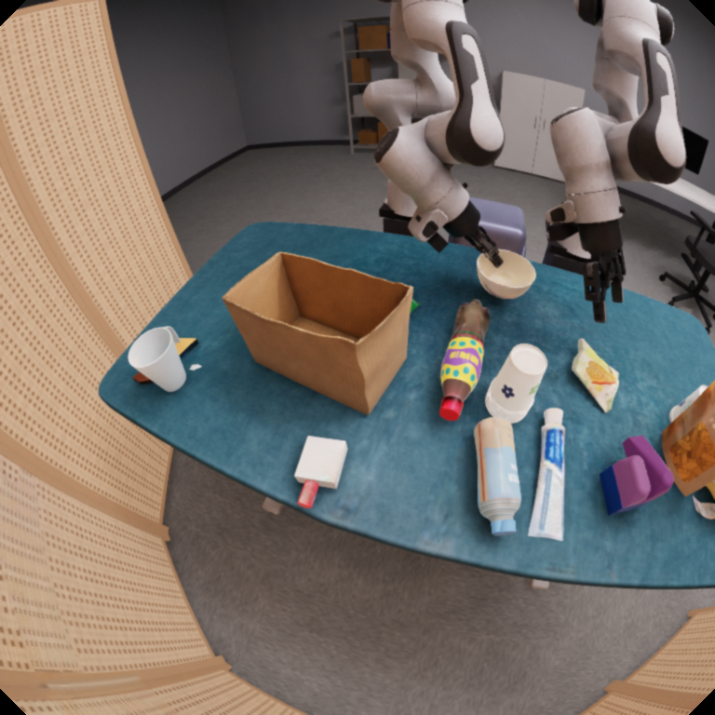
Input: What's the range from the camera to the cream bowl located at (515, 269)?
Options: 0.944 m | 0.640 m
Output: 0.640 m
Input: Is the blue-capped bottle located at (497, 463) more than 0.16 m from where the picture was taken?
Options: No | Yes
Output: Yes
Input: depth check: the cardboard box located at (326, 325) beyond the surface at (249, 303)?
Options: No | Yes
Output: Yes
Input: Distance of the surface at (631, 494) from the lens?
Options: 0.118 m | 0.194 m | 0.320 m
Output: 0.320 m
Input: Depth of the mug located at (160, 344) from the viewer?
Options: 3.965 m | 1.061 m | 0.549 m | 2.051 m
Output: 0.549 m
Input: State how much farther from the camera the surface at (54, 437) is than the surface at (548, 482).
Options: 0.218 m | 0.107 m
Output: 0.218 m
Input: Which is the closer of the two, the surface at (149, 438) or the surface at (364, 307)?
Options: the surface at (149, 438) | the surface at (364, 307)
Output: the surface at (364, 307)
Input: i need the depth for the surface at (61, 164)
Options: 0.970 m | 0.578 m | 1.630 m | 2.740 m
Output: 0.578 m
